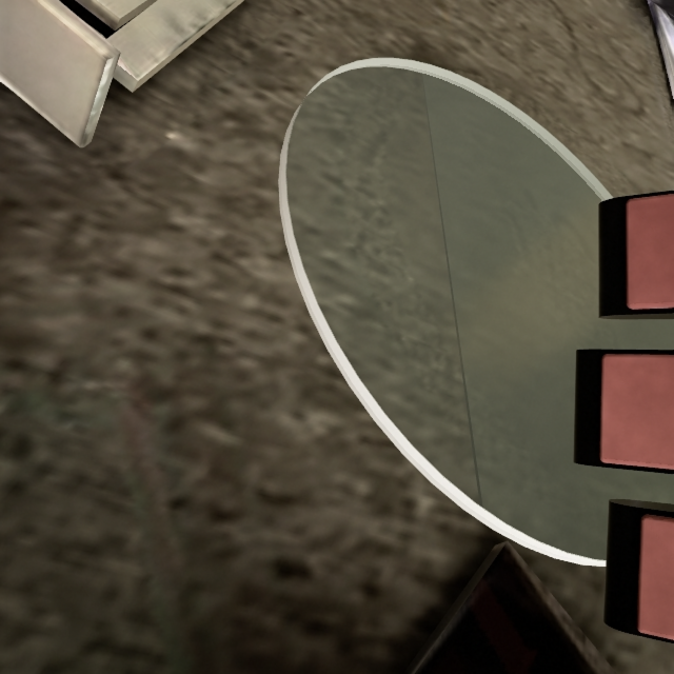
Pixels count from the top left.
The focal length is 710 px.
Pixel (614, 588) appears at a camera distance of 6 in.
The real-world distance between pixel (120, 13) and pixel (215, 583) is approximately 5 in.
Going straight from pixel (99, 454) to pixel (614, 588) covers 4 in.
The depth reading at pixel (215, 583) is 5 in.
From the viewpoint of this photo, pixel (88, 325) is 5 in away.
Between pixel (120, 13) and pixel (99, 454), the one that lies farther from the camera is pixel (120, 13).
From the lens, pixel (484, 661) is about 5 in away.
